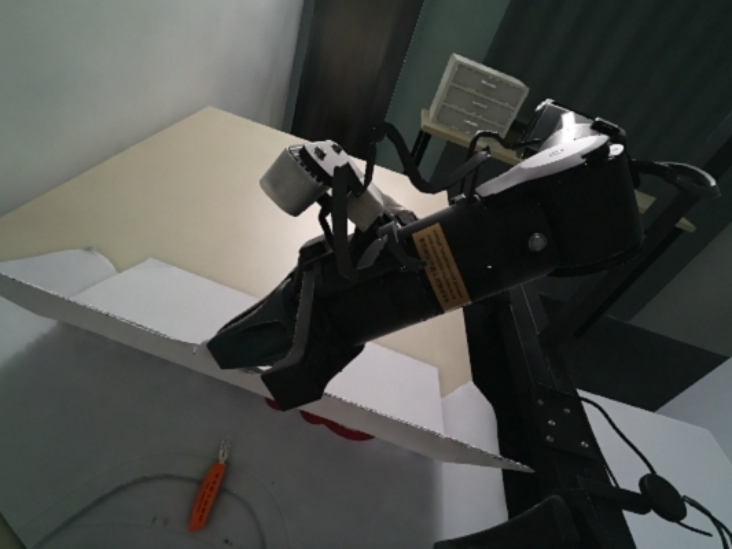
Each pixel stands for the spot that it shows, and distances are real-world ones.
Straight-line distance, the point at (x=36, y=479) to the point at (x=261, y=492): seven inches.
Straight-line distance, the point at (x=181, y=416) to the point at (x=294, y=537): six inches.
Straight-line distance, the point at (x=287, y=88) to the point at (x=600, y=535): seventy-seven inches.
Looking at the point at (x=407, y=151) and the point at (x=287, y=88), what sits nearer the lens is the point at (x=407, y=151).
Seen from the camera, the point at (x=261, y=492) lies at a depth of fourteen inches.
